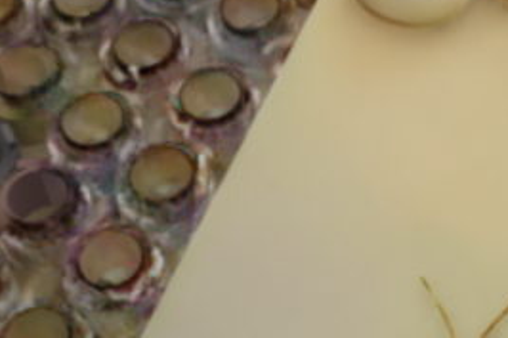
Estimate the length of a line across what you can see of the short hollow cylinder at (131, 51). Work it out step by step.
Actual size: about 5.6 cm
Edges: (101, 31), (176, 81)
Size in the image = sqrt((176 - 101)^2 + (81 - 31)^2) = 90 px
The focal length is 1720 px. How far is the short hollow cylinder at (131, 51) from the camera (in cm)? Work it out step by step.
Depth = focal length * actual size / size in the image = 1720 * 5.6 / 90 = 107.0 cm
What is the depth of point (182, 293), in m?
0.671
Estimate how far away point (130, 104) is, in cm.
101.3
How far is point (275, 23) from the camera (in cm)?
104.1
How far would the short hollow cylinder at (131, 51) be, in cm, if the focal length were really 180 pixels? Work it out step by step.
Depth = focal length * actual size / size in the image = 180 * 5.6 / 90 = 11.2 cm
